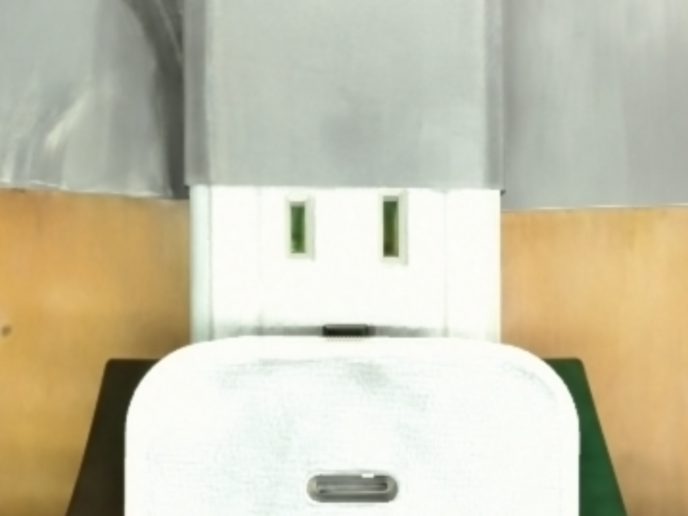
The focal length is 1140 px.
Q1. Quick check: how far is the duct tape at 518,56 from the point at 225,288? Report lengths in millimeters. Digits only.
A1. 64

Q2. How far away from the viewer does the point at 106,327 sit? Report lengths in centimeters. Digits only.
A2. 18

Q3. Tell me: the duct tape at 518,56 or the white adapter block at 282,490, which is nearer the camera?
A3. white adapter block

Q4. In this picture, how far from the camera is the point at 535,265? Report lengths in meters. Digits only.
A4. 0.18

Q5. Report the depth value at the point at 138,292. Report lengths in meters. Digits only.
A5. 0.18

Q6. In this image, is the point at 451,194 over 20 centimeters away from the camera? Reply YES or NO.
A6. NO.

